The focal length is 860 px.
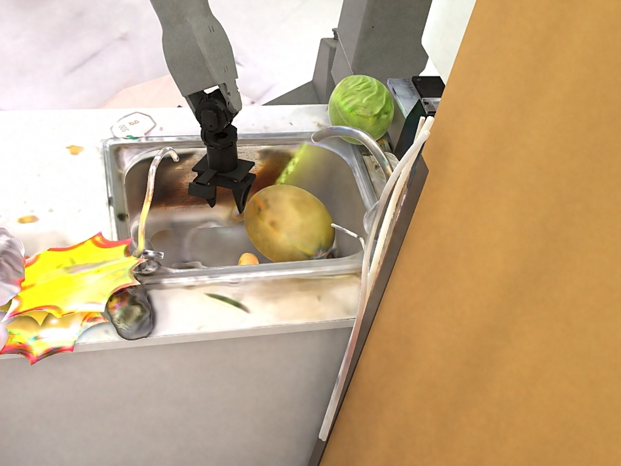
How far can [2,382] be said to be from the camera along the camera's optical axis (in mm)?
1454

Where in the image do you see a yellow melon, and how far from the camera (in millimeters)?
(282, 213), 1717 millimeters

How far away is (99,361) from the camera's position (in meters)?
1.469

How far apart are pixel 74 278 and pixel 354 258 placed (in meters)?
0.507

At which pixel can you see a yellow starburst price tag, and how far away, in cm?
[79,280], 142.9 cm

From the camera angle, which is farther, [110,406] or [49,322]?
[110,406]

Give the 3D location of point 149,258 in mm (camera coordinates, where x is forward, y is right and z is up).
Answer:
(1722, -323, -52)

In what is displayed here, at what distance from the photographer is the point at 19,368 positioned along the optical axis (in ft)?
4.700

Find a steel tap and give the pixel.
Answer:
(386,168)

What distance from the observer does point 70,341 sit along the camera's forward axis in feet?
4.537

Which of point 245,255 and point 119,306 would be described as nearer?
point 119,306

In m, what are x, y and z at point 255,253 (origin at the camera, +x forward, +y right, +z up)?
(1.823, -0.116, -0.043)

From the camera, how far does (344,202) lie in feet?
5.931

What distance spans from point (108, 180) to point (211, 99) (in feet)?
0.872

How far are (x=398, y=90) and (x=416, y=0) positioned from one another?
22.1cm

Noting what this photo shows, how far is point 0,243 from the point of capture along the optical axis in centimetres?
140.8

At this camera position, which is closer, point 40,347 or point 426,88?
point 40,347

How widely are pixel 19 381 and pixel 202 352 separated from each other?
1.029ft

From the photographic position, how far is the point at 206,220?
185.7 centimetres

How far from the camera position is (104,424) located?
1632 millimetres
